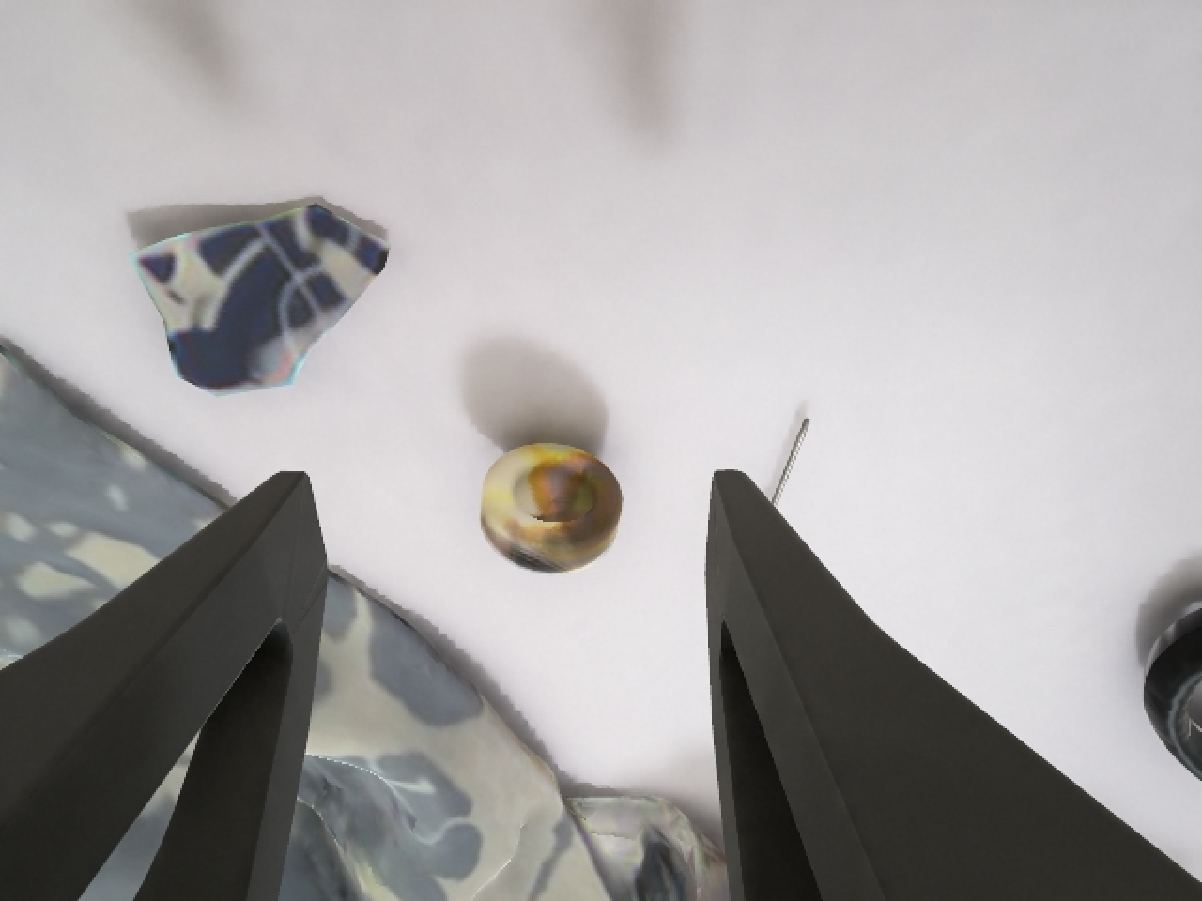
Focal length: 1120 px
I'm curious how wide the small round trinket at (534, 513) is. Best guess: 1.8 cm.
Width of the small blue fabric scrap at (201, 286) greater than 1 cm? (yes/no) Yes
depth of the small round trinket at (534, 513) 14.2 cm or so.
